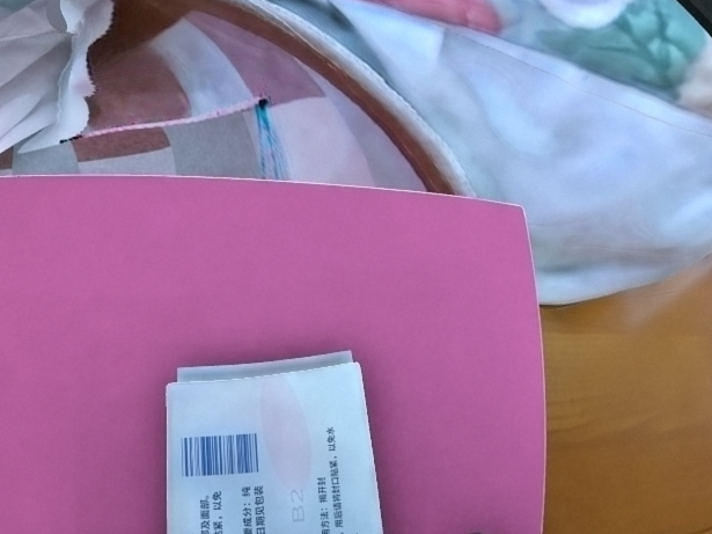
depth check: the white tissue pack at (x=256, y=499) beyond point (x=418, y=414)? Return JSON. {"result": false}
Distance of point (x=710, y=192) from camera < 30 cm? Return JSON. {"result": true}
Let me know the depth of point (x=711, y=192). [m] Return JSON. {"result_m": 0.173}
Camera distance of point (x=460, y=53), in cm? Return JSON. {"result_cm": 16.0}
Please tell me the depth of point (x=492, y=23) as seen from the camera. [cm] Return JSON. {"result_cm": 14.4}
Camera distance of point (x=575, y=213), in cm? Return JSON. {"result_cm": 19.6}
